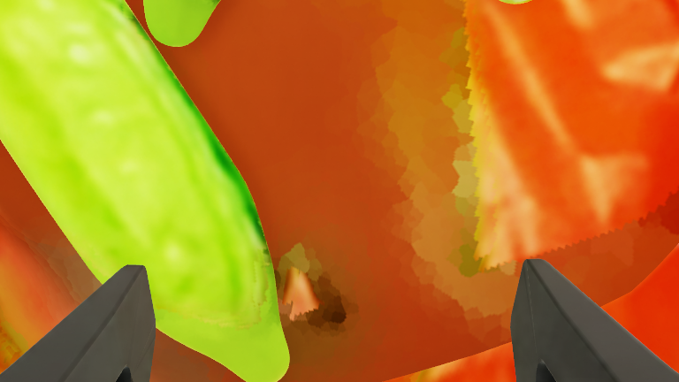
Input: How far off is point x=229, y=206 from whoever took this picture (cm)? Round it. Answer in a sentence.
Output: Relative to the camera, point x=229, y=206 sits at a depth of 18 cm.
Input: Tell me the distance from the viewpoint to point x=489, y=148. Report lengths in cm. Round it. Answer in a sentence.
Output: Measured from the camera, point x=489, y=148 is 19 cm away.
Input: Measure the straight-line distance from point x=229, y=206 to point x=232, y=26. Report lengths in cm. Round it. Answer in a sentence.
Output: The distance of point x=229, y=206 from point x=232, y=26 is about 5 cm.
